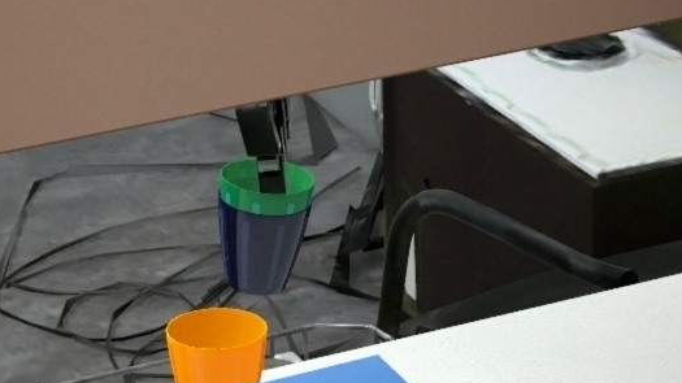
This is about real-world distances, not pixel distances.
- point column 474, row 166–point column 476, row 377 distance: 1.9 m
- measured depth of point column 524, row 361: 3.0 m
- sensor-to-point column 542, row 217 distance: 4.7 m
- point column 456, row 214 camera distance: 3.8 m
- point column 474, row 166 z-depth: 4.9 m
- lens-to-point column 674, row 279 distance: 3.1 m
- range to point column 476, row 377: 3.0 m
